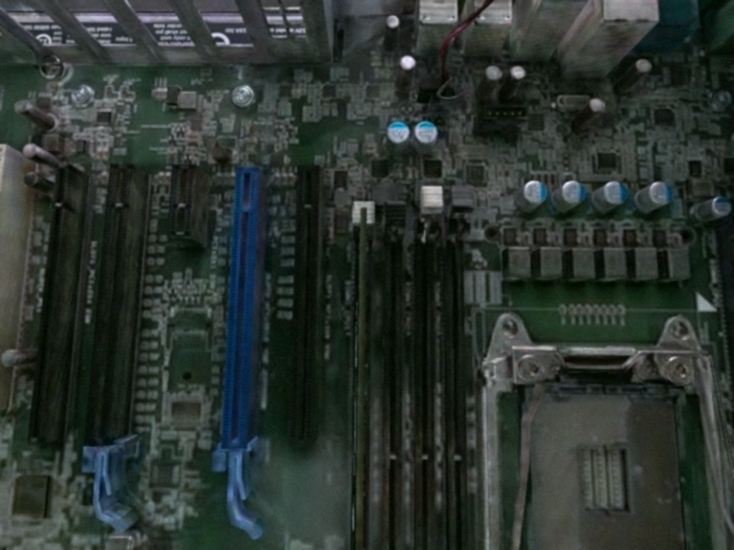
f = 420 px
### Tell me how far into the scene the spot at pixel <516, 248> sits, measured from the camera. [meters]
0.138 meters.

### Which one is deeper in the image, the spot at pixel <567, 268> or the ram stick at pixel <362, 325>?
The spot at pixel <567, 268>.

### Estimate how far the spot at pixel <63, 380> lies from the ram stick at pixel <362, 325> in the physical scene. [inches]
4.1 inches.

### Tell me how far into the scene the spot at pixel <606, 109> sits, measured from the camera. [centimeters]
15.1 centimeters.

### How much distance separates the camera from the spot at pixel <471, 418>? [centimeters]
13.8 centimeters.

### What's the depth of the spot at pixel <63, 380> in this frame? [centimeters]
13.7 centimeters.

